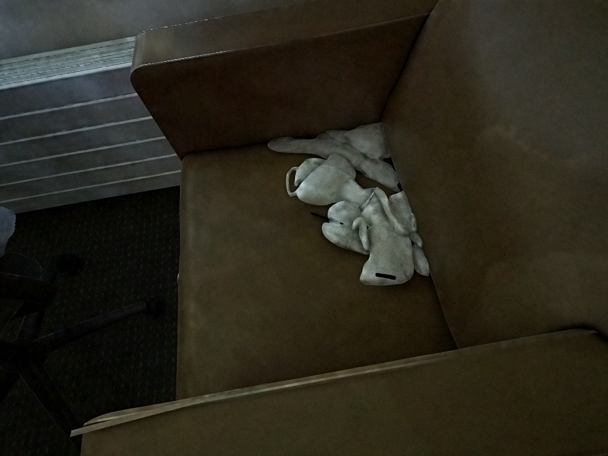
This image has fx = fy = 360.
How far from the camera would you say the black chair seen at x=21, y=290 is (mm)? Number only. 652
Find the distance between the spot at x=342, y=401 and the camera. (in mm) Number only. 367
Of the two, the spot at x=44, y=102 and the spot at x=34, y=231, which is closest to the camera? spot at x=44, y=102
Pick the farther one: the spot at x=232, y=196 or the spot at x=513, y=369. spot at x=232, y=196
